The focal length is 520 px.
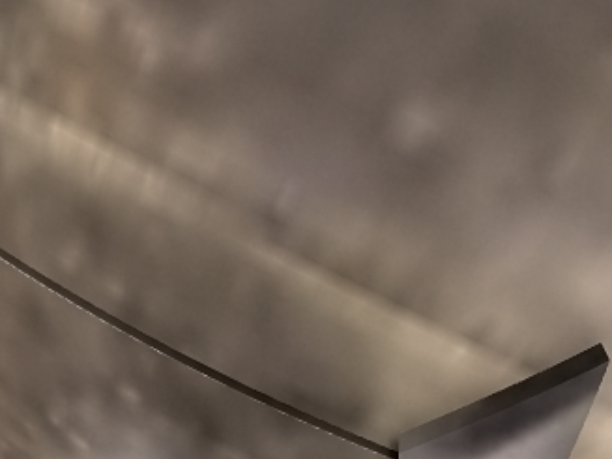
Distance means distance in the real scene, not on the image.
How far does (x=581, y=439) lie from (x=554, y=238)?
47 millimetres

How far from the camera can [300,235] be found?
0.285 feet

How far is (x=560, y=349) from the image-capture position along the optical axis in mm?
84

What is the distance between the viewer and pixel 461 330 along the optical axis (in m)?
0.087

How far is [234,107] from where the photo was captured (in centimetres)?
8.2

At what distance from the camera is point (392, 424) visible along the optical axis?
0.322 ft

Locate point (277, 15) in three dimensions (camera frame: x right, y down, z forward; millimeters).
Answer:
(-5, -32, 75)

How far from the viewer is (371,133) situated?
0.256ft

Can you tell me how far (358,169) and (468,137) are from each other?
0.018m

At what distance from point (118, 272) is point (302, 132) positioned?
0.047 metres

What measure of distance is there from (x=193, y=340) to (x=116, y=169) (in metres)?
0.036

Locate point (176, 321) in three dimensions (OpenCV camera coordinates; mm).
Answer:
(-26, 17, 100)

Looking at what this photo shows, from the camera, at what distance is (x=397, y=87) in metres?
0.074

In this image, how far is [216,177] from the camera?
0.087 metres

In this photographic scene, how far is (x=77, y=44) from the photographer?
3.29 inches

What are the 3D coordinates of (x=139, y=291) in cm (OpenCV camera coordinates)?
(-3.4, 1.1, 9.9)
